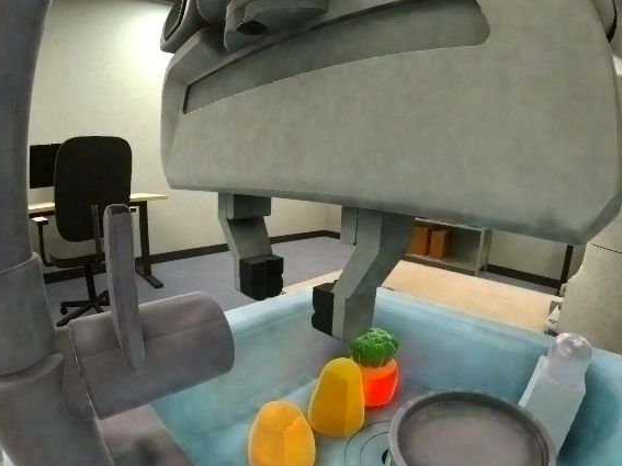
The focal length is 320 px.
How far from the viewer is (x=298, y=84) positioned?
0.290 ft

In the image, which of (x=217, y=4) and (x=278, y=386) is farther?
(x=278, y=386)

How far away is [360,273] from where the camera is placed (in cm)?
9.0

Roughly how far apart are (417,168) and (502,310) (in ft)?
1.703

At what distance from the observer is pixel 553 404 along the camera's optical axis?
0.109 meters

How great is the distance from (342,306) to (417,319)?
131 millimetres

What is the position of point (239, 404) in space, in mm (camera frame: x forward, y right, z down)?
(169, -45, 103)

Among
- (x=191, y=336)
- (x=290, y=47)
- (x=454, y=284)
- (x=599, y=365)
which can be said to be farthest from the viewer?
(x=454, y=284)

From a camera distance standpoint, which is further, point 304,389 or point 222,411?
point 304,389

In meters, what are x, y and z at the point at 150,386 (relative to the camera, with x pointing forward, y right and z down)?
(0.056, -0.035, 0.032)

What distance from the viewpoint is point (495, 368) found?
0.541 feet

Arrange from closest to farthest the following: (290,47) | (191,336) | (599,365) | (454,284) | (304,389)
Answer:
1. (191,336)
2. (290,47)
3. (599,365)
4. (304,389)
5. (454,284)

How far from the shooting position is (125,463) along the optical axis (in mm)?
59

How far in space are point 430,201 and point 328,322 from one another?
0.056 metres

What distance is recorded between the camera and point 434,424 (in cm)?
9.9

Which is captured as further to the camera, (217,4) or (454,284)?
(454,284)

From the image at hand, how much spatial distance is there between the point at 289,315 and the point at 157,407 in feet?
0.339

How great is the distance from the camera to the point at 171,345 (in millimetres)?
61

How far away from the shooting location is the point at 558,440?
4.07 inches

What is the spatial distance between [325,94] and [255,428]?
142mm

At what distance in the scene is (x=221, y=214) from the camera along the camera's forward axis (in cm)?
14.0

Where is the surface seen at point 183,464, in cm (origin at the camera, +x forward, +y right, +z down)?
(6.3, -3.5, 6.0)

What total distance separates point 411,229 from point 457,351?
5.29 inches
